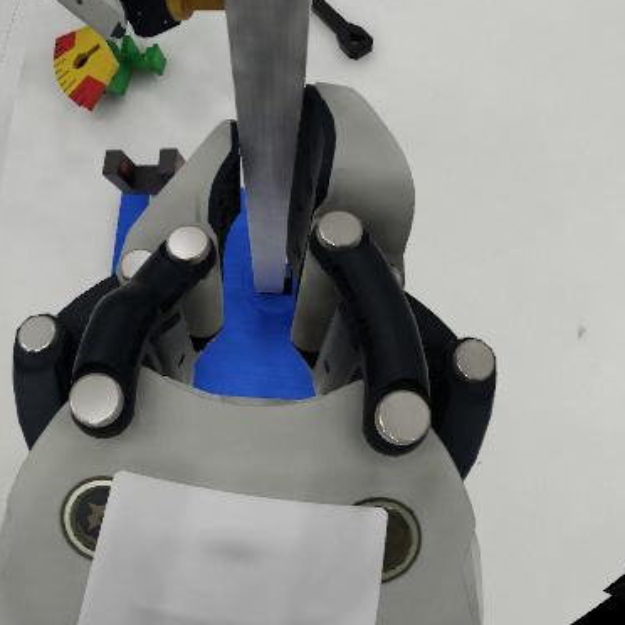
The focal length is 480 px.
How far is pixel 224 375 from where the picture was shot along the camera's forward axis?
286 mm

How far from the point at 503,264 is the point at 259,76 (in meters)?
0.256

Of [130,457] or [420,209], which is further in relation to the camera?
[420,209]

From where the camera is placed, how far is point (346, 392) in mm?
75

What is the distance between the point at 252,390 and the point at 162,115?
0.668 feet

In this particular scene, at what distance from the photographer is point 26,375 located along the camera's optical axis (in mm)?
74

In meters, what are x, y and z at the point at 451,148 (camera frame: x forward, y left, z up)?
(0.307, -0.096, 0.106)

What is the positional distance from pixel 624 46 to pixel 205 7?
40.9 centimetres

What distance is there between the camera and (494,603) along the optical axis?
0.278 metres

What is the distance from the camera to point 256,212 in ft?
0.476

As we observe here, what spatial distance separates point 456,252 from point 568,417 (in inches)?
5.32

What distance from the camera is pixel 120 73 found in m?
0.300

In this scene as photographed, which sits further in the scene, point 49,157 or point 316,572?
point 49,157

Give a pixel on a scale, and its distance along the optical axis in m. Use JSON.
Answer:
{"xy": [101, 59], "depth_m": 0.286}

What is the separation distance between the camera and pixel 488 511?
0.285 metres

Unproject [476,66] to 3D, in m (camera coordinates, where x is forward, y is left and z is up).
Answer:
(0.312, -0.128, 0.172)

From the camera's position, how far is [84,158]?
0.314 metres

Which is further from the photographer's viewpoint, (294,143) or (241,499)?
(294,143)
